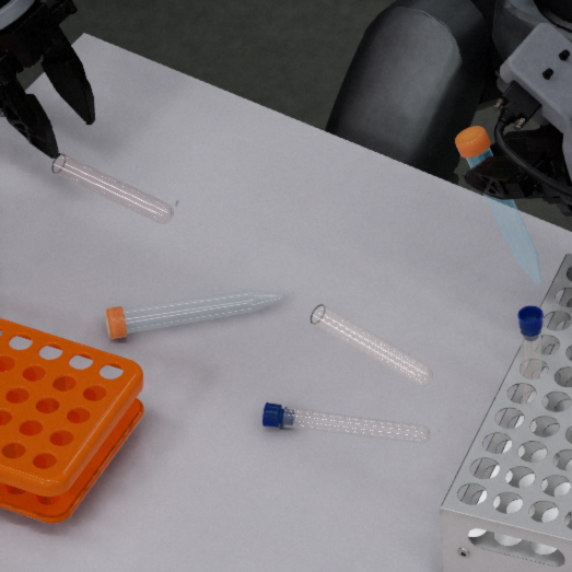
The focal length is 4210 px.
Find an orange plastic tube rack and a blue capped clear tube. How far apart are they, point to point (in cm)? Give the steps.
Orange plastic tube rack: pixel (65, 444), depth ≈ 272.8 cm
Blue capped clear tube: pixel (307, 418), depth ≈ 275.5 cm
Offset in the image plane ≈ 15.7 cm
Depth offset = 275.5 - 272.8 = 2.7 cm
Distance = √(offset in the image plane² + depth offset²) = √(15.7² + 2.7²) = 15.9 cm
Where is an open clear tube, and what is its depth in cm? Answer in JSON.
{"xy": [78, 172], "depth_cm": 292.4}
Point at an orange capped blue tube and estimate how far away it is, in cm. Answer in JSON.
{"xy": [515, 242], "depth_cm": 269.6}
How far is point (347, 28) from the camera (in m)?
4.066
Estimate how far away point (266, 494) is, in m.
2.723
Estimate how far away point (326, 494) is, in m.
2.724
